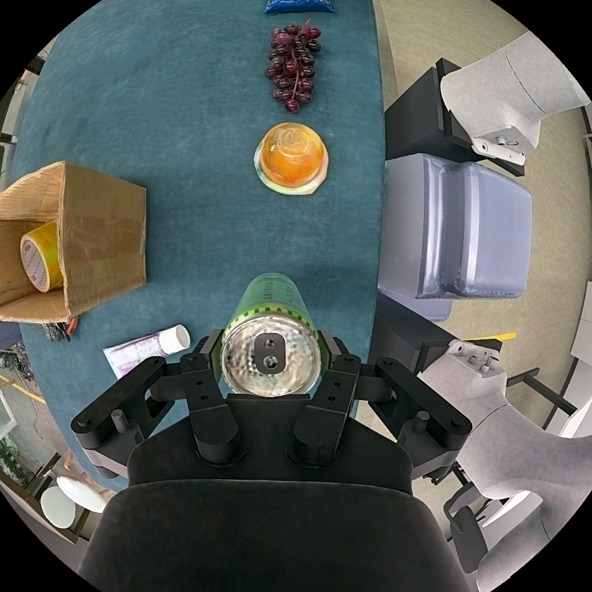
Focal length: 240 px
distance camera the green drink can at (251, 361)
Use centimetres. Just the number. 12.6
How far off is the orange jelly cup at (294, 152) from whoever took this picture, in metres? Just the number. 0.217
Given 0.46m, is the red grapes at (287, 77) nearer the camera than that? yes
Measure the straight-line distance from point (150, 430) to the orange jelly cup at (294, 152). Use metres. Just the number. 0.252
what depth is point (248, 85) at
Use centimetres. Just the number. 23.8
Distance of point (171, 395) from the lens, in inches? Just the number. 3.9
